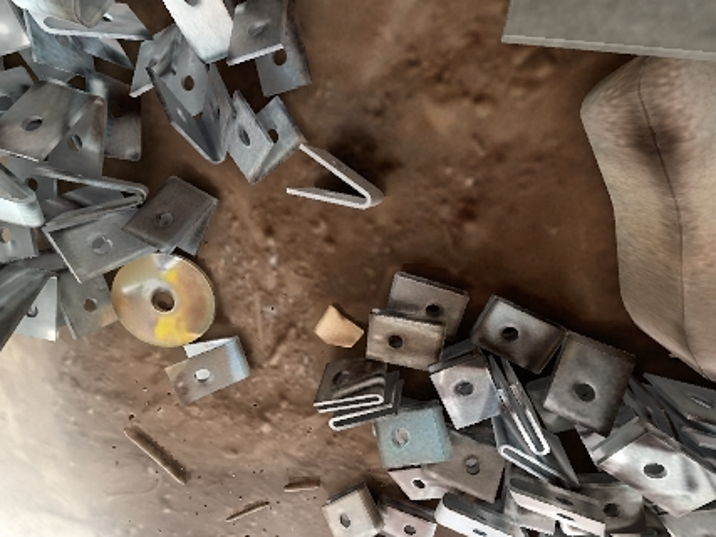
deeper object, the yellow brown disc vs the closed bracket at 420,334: yellow brown disc
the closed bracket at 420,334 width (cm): 4.1
